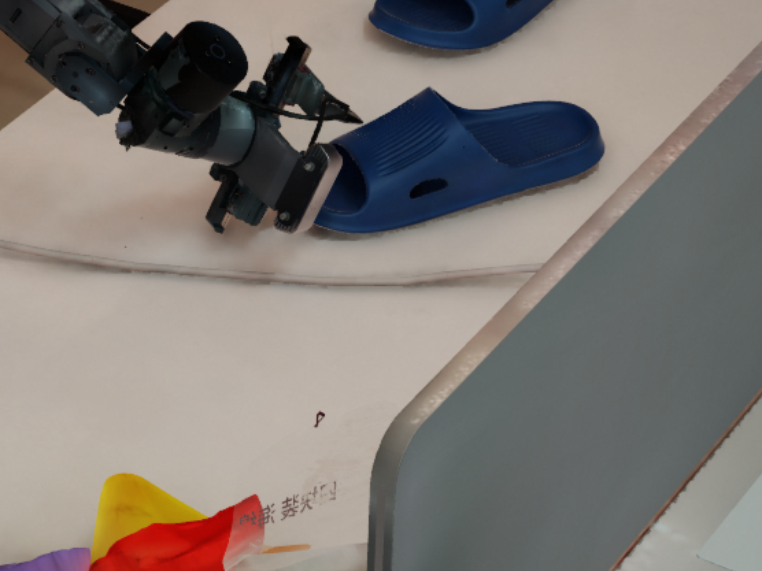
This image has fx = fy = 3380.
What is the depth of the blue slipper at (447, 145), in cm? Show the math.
Actual size ≈ 10.7 cm
Opposite edges: (429, 86), (467, 209)
Apparent size = sqrt((467 - 429)^2 + (209 - 86)^2) = 129 px
Depth = focal length * actual size / apparent size = 3380 * 10.7 / 129 = 280.4 cm
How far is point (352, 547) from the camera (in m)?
2.23
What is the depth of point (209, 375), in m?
2.62
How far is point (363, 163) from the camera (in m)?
2.77
